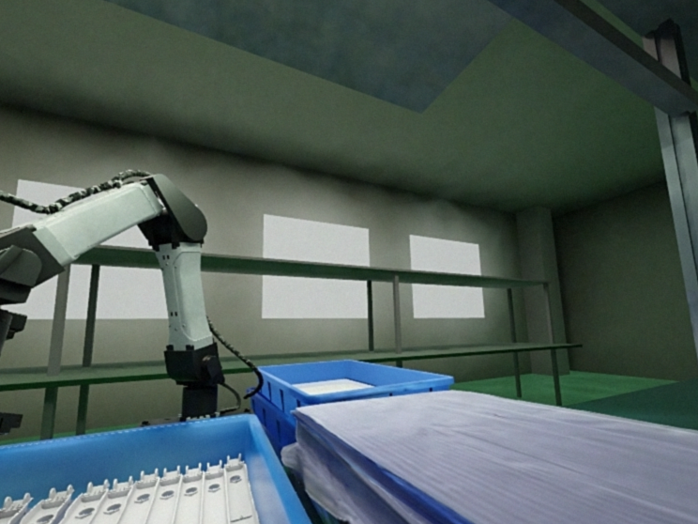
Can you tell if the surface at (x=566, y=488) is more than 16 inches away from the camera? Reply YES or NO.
NO
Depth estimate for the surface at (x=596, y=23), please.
I'd estimate 15.7 inches.
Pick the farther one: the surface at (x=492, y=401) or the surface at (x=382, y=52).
I think the surface at (x=382, y=52).
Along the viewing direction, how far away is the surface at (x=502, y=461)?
Somewhere near 9.4 inches.
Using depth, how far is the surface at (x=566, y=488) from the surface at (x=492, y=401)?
I'd say 12.8 inches.
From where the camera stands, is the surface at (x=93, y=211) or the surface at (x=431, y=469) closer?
The surface at (x=431, y=469), I think.
